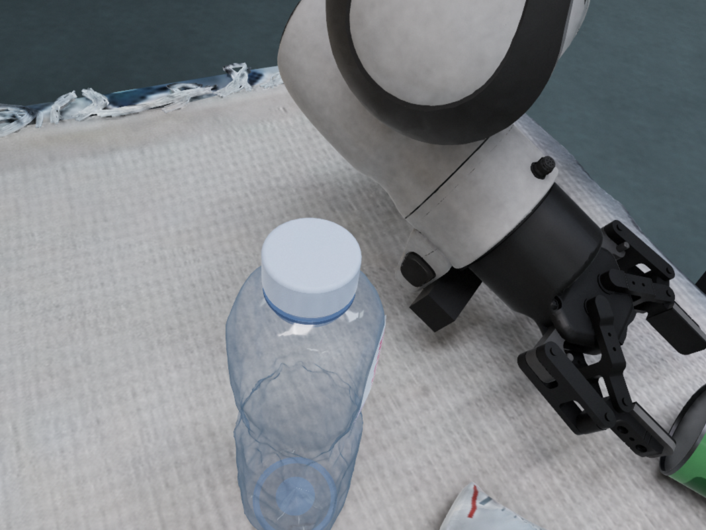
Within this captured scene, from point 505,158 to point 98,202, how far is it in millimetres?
360

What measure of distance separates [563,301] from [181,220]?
0.325 metres

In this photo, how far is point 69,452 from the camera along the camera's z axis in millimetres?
389

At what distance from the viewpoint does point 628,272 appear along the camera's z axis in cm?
43.0

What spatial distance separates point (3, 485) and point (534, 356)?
12.74 inches

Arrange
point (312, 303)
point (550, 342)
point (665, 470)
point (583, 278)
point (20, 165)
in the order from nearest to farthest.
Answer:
point (312, 303) < point (550, 342) < point (583, 278) < point (665, 470) < point (20, 165)

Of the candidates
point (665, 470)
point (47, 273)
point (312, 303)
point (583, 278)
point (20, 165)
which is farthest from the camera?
point (20, 165)

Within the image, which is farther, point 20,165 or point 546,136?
point 546,136

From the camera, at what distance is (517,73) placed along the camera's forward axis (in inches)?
9.05

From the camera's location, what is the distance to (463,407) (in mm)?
435

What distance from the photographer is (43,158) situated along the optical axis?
0.564 metres

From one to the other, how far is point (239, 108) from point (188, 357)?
0.993 feet

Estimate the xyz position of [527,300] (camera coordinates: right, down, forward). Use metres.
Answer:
(0.104, 0.021, 0.364)

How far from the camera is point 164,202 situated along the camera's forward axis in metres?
0.541

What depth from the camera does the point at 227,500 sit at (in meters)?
0.379

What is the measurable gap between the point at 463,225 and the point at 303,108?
4.72 inches

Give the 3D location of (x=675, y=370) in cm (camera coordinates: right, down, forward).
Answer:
(25.3, 8.3, 47.3)

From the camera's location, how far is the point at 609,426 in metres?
0.338

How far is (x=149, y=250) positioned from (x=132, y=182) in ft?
0.277

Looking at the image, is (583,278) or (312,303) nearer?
(312,303)

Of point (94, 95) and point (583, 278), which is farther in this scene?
point (94, 95)

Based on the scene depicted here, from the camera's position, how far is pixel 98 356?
0.436 m

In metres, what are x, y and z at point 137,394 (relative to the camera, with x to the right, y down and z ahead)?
(-0.146, 0.088, 0.420)
